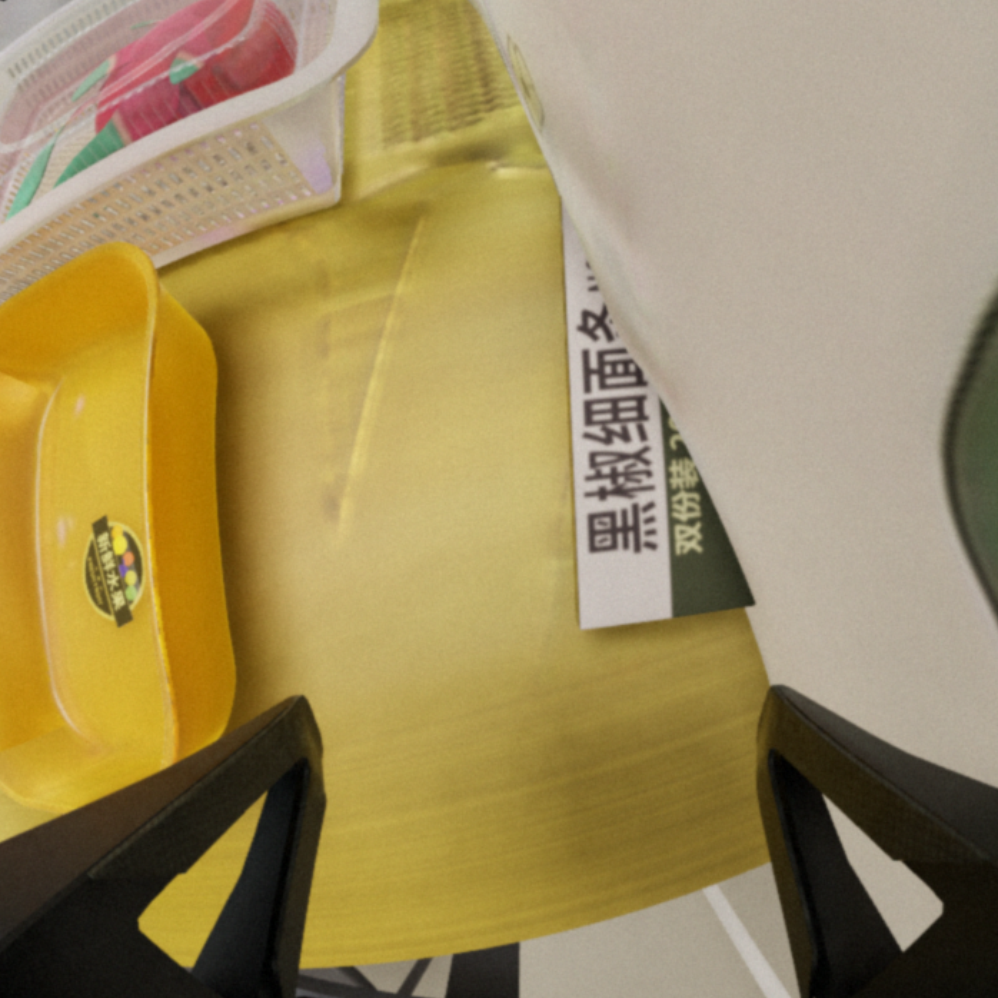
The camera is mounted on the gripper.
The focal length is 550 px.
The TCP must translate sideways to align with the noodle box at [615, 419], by 2.9 centimeters to the right.
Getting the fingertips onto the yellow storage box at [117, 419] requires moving 20.9 centimeters to the left, 3.7 centimeters up and 15.1 centimeters forward.
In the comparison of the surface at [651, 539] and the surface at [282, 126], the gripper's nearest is the surface at [651, 539].
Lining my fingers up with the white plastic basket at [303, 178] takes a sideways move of 10.0 centimeters to the left.
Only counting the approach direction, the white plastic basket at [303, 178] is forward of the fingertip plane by 17.0 centimeters.
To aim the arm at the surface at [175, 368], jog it 14.0 centimeters to the left and 5.9 centimeters up.
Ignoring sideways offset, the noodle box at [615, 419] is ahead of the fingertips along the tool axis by 11.1 centimeters.
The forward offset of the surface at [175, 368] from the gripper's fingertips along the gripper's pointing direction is 11.8 centimeters.
